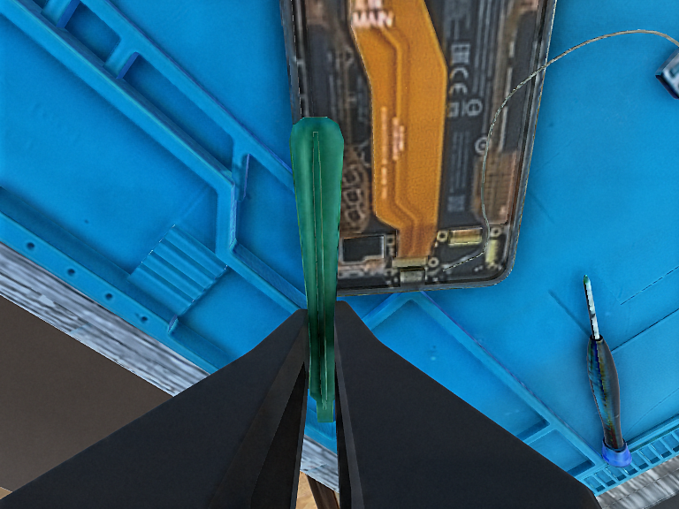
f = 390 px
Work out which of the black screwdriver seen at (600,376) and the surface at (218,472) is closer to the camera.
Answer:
The surface at (218,472).
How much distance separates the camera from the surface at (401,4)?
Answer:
~10.7 cm.
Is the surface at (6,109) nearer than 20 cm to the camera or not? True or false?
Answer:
True.
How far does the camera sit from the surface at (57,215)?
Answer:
~14.1 cm.
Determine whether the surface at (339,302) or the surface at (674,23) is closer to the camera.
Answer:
The surface at (339,302).
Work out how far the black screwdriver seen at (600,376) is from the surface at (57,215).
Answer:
~23.1 cm.
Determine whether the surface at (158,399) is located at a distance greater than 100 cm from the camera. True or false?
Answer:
False.
